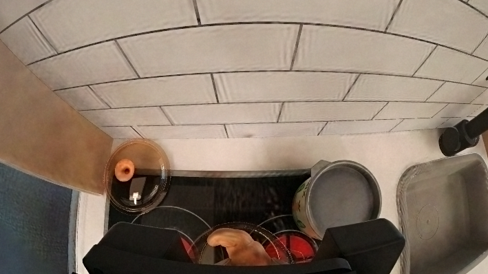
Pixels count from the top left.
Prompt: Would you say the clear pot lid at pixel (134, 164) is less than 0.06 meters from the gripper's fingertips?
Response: no

